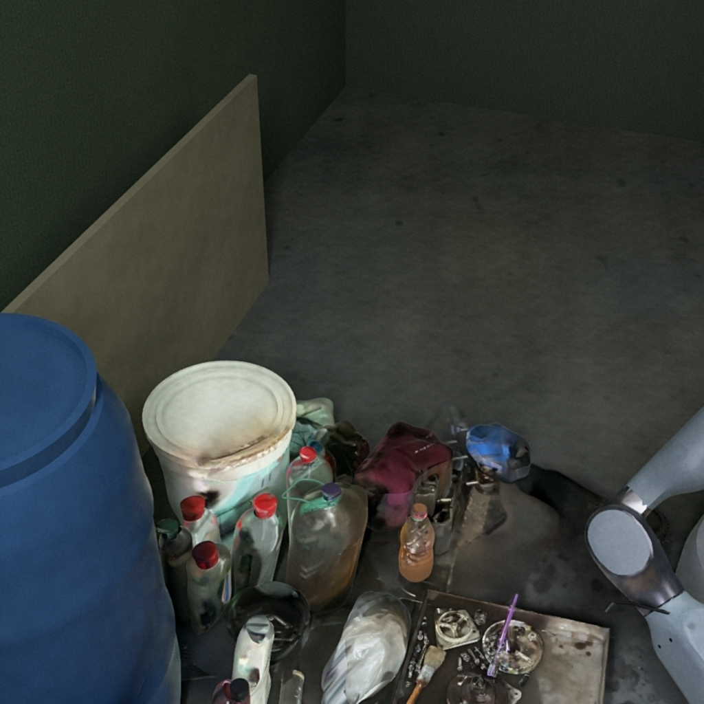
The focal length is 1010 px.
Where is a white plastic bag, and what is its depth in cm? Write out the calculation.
Location: (368, 663)
Opposite edges: (339, 640), (399, 669)
Size in the image = √((399 − 339)² + (669 − 640)²) = 67 px
Physical size ≈ 11.8 cm
Distance from the camera = focal length × physical size ÷ size in the image = 1010 × 11.8 ÷ 67 = 177.9 cm
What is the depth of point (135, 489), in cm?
144.3
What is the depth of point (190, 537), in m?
1.868
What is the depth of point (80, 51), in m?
2.148
